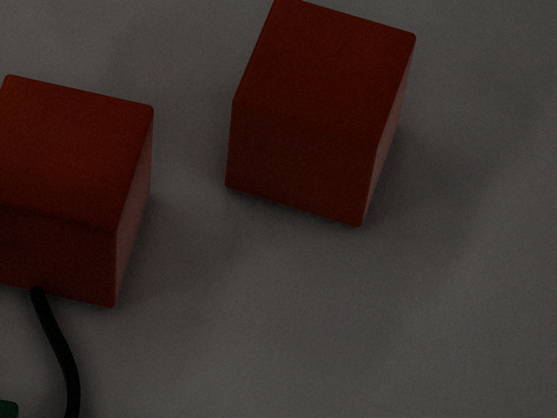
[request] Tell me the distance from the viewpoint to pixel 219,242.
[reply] Somewhere near 71.4 centimetres.
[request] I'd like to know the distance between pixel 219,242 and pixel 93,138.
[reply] I'd say 6.6 centimetres.
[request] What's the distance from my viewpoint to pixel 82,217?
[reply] Somewhere near 65.5 centimetres.
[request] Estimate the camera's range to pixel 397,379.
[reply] Somewhere near 69.0 centimetres.
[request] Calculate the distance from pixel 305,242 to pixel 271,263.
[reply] Close to 1.5 centimetres.
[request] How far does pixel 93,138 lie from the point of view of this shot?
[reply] Pixel 93,138 sits about 67.2 centimetres away.
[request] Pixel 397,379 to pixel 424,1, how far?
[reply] Close to 16.0 centimetres.
